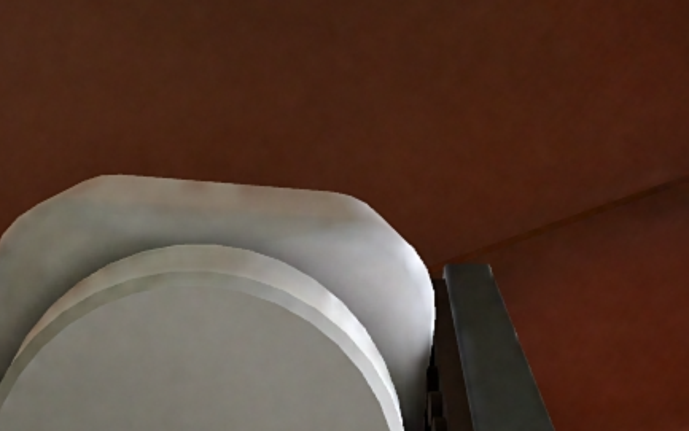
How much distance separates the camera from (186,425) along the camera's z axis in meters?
0.13

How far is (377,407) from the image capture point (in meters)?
0.13

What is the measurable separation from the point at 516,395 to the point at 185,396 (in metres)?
0.03

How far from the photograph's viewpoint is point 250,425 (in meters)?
0.13

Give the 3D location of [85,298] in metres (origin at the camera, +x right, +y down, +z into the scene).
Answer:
(-0.020, 0.007, 0.129)

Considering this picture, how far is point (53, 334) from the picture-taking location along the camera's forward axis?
0.13 metres

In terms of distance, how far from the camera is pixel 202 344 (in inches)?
5.04

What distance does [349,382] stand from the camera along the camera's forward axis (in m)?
0.13

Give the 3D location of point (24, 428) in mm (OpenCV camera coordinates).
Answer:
(-25, 17, 128)

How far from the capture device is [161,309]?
128 mm

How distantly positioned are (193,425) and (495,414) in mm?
28

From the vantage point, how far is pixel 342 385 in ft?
0.42

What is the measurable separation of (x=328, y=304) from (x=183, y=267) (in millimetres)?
14

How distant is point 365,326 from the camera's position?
148 mm

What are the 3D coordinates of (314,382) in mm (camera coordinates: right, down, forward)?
(-2, 13, 129)
